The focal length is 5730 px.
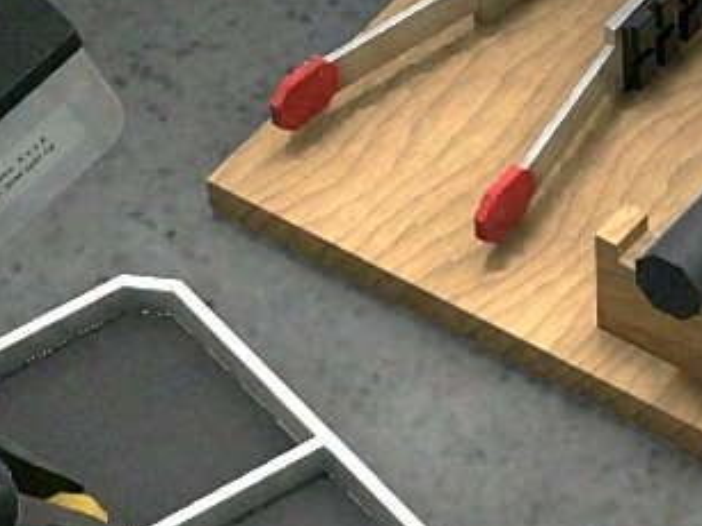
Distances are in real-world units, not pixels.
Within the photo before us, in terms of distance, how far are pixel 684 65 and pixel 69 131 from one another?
22.7 centimetres

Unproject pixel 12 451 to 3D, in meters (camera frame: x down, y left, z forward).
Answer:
(0.032, 0.057, 0.968)

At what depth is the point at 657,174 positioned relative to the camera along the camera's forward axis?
3.483 feet

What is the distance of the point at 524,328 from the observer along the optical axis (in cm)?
103.6

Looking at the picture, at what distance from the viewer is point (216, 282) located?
106.0 centimetres

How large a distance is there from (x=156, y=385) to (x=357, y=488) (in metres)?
0.047

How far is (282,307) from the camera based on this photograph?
105.4cm

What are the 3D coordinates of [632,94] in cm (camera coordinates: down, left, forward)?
(-3.2, -5.3, 107.7)

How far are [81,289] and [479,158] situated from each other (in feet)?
0.256

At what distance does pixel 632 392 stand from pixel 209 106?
4.57 inches

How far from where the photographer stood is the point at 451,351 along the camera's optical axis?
104.5 centimetres

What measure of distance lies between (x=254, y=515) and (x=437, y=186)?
0.090 meters

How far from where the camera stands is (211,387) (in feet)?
3.358

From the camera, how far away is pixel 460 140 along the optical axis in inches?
42.15

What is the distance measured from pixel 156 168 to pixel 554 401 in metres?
0.097

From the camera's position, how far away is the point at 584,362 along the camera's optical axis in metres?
1.029

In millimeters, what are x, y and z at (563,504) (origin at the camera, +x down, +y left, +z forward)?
(43, -38, 1017)

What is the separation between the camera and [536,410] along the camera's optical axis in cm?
103.3
